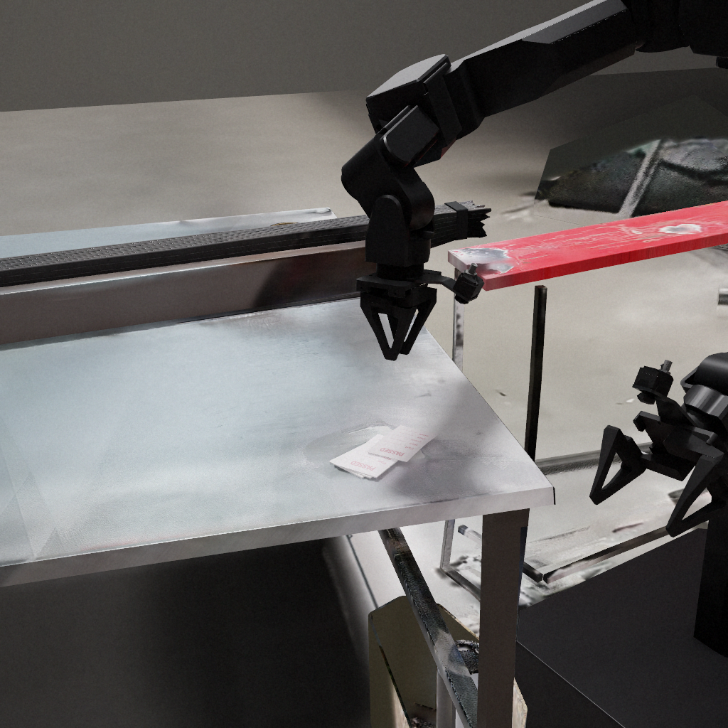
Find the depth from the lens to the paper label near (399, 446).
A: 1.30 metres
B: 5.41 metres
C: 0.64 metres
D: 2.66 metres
A
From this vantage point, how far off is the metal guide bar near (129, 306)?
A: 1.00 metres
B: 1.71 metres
B
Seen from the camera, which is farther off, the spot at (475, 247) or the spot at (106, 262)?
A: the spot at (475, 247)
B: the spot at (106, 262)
A
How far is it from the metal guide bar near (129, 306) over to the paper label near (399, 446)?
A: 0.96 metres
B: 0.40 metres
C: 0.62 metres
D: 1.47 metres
C
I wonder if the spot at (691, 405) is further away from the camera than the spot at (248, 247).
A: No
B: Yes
A
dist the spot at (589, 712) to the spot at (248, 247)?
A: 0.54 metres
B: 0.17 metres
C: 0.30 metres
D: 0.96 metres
D
